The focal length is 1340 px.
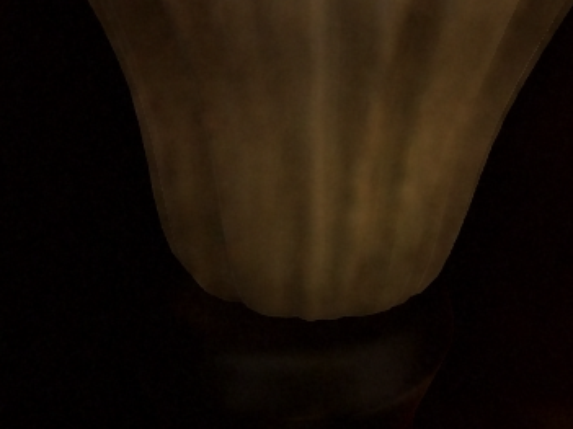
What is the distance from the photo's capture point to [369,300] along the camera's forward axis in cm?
11.4

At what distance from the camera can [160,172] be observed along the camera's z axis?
0.373ft

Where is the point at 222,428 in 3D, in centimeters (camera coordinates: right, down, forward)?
(-0.6, 1.9, 12.0)

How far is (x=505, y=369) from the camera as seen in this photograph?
0.489 ft

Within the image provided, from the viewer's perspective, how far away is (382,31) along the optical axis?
9.4 cm

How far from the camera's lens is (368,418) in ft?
0.393

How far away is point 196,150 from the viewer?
0.109 metres

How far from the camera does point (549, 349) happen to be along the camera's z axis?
14.6 cm

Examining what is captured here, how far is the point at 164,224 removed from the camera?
0.395ft

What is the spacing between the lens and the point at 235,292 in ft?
0.387

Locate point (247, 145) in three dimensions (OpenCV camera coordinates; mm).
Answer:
(-3, -5, 103)
